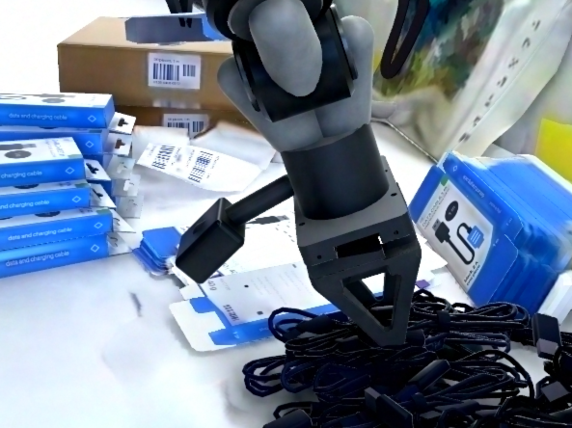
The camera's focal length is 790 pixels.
Prompt: does the cable hank at column 410, row 402 sit further than 900 mm away from the lens
Response: No

Prompt: Quick one: depth of the cable box at column 3, row 207? (in millimetres) Tell me briefly.
Response: Estimated at 679 mm.

Prompt: Determine the distance from the black coiled cable at column 461, row 322 to pixel column 436, row 97. (in millimetres) Tell me briefly.
Response: Roughly 625 mm in a straight line.

Prompt: Which one is closer to the lens, the black coiled cable at column 461, row 322 or pixel column 345, row 47, in this image? Answer in a sentence.
Response: Pixel column 345, row 47 is closer.

Prompt: Is pixel column 511, row 23 less than 600 mm out from the lens?
Response: No

Prompt: I'd like to know the distance between pixel column 345, row 47 and the cable box at column 3, row 207. (in millimetres) Tell me briefly.
Response: Approximately 396 mm.

